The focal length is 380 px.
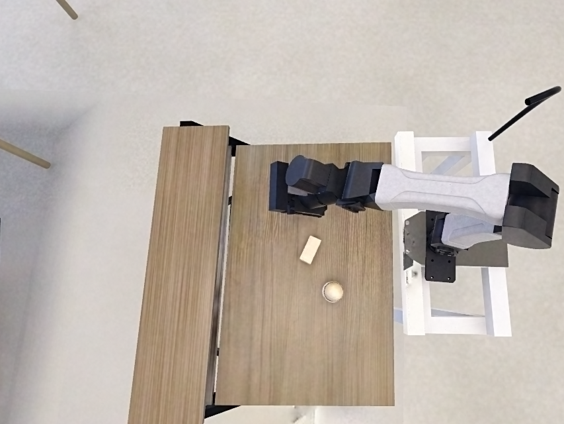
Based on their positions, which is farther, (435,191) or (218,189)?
(218,189)

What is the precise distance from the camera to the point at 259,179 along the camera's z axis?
98.4cm

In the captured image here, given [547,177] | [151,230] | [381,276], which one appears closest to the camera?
[547,177]

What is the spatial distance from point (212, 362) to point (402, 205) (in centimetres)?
59.1

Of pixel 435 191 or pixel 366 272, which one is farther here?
pixel 366 272

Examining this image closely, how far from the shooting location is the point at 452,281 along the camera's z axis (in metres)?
0.912

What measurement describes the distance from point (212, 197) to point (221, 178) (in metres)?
0.045

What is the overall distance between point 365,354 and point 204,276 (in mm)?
415

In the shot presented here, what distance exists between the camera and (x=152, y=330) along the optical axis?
803mm

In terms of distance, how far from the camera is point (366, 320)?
90.7cm

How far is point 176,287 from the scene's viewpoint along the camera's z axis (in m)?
0.817

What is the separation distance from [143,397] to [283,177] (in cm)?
52.4

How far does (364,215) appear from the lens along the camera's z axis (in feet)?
3.125

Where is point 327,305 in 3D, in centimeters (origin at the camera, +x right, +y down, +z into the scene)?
(10.9, 22.2, 91.8)

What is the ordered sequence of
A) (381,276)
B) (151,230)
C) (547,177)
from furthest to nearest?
(381,276), (151,230), (547,177)

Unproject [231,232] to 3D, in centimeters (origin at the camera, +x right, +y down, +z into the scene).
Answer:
(-12.5, 5.2, 96.3)

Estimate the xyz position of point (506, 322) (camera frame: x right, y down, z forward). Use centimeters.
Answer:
(52.8, 25.9, 89.7)

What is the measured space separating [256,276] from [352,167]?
1.381 ft

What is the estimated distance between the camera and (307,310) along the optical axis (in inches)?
36.17

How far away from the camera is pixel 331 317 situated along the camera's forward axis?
913 millimetres

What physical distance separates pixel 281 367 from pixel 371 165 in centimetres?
53.8

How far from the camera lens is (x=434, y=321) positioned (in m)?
0.945

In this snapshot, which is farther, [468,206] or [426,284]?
[426,284]
